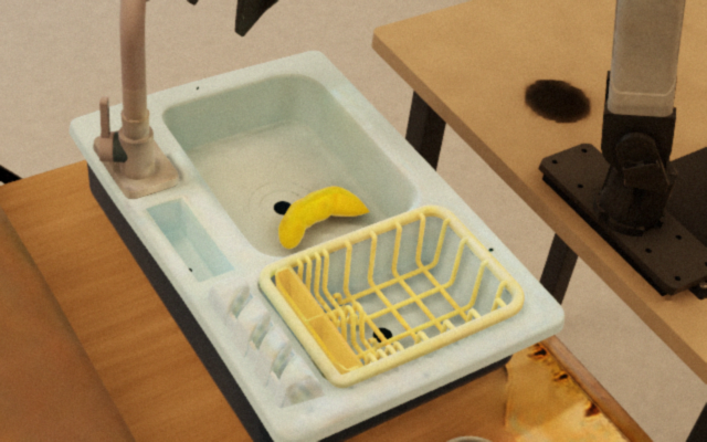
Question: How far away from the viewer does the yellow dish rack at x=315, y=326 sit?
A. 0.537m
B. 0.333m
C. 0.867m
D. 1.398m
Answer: C

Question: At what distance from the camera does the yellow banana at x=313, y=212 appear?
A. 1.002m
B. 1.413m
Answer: A

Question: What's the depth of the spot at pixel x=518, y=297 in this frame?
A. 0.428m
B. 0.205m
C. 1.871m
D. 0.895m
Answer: D

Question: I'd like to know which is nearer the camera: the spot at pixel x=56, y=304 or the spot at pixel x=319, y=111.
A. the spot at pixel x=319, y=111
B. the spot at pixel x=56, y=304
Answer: B

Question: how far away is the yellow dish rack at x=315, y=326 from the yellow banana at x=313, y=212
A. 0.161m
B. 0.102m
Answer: A

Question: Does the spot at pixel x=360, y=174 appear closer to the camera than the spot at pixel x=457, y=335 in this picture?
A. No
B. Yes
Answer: A

